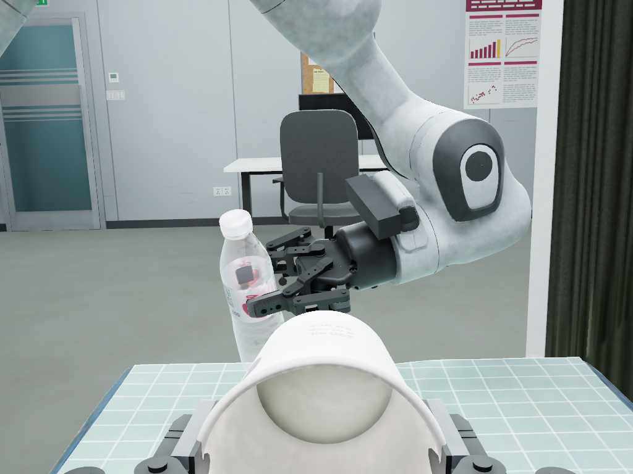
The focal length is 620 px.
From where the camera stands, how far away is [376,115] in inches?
28.97

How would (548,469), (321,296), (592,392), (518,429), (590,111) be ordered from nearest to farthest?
(548,469) < (321,296) < (518,429) < (592,392) < (590,111)

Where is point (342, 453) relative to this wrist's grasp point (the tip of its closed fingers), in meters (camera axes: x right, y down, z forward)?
(0.009, 0.022, 0.034)

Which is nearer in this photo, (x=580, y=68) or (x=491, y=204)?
(x=491, y=204)

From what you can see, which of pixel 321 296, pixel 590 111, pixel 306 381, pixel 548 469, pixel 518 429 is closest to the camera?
pixel 548 469

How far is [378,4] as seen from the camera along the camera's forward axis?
1.916 feet

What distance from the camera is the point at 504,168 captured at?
0.675 metres

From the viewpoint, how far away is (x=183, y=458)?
169 mm

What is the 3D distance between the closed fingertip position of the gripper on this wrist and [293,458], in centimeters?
3.7

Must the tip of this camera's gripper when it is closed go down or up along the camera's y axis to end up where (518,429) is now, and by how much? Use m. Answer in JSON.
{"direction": "down", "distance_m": 0.170}

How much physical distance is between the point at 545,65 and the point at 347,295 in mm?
877

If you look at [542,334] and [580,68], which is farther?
[542,334]

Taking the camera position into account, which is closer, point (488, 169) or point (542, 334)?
point (488, 169)

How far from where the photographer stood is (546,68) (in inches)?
50.10

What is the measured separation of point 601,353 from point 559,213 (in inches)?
11.86

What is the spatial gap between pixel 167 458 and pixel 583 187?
1.245 m

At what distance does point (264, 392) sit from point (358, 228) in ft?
1.478

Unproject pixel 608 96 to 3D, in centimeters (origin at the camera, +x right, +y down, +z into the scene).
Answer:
(55.9, -26.9, 118.2)

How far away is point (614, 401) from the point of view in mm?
808

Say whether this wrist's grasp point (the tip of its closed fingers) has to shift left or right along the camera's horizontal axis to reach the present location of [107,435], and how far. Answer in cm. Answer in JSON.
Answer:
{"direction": "left", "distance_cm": 25.9}

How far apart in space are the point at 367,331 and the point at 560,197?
3.895ft

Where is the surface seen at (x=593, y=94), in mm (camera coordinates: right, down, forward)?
(541, -280, 1208)

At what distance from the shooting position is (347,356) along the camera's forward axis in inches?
7.19

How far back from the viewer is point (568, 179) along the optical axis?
1.281 metres

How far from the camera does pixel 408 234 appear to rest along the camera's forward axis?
665 millimetres

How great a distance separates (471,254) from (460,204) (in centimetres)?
7.3

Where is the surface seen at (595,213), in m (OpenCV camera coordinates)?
(0.560, -0.046, 1.239)
